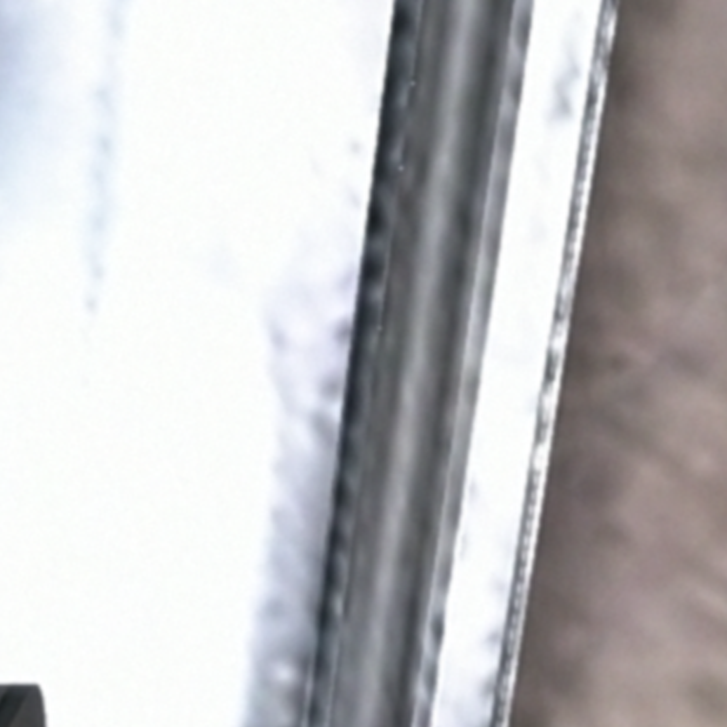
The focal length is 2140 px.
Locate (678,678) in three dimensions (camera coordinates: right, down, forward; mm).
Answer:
(31, 31, 209)

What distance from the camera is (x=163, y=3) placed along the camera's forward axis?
0.665 feet

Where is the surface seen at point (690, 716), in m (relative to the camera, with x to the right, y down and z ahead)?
(0.032, 0.035, 0.210)

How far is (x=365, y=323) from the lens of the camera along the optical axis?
206mm

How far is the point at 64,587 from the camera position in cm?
21.8

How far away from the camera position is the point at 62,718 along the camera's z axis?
221 mm

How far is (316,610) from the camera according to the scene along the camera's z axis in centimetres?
21.3

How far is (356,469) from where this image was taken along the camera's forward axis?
20.8cm

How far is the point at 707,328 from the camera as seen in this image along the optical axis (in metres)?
0.20

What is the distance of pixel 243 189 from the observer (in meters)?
0.20

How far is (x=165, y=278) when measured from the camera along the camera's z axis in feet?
0.69
